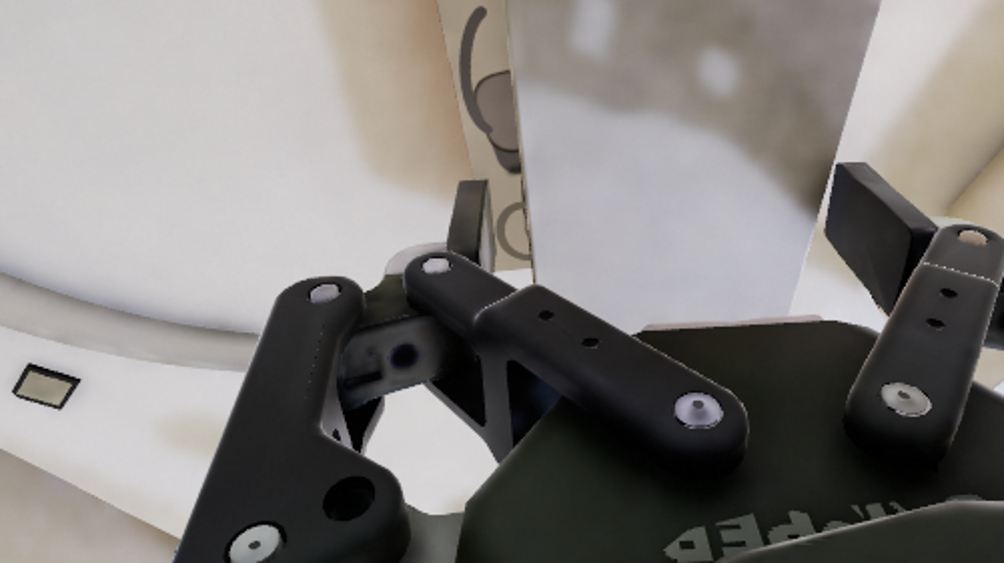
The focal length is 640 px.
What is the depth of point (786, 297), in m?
0.19
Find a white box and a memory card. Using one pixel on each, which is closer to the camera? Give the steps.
White box: at (666, 77), depth ≈ 13.7 cm
Memory card: at (57, 391), depth ≈ 33.2 cm
Depths: 13.7 < 33.2
Closer to the camera: white box
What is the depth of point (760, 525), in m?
0.07
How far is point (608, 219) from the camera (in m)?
0.16
